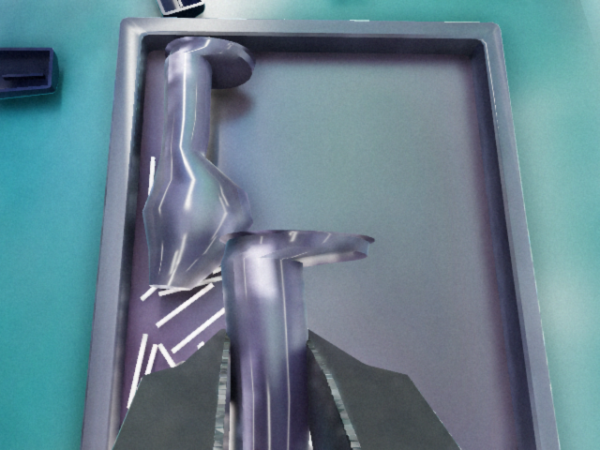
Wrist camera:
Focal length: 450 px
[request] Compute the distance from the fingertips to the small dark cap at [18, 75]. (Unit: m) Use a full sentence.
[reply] The straight-line distance between the gripper tips and the small dark cap at [18, 75] is 0.153 m.
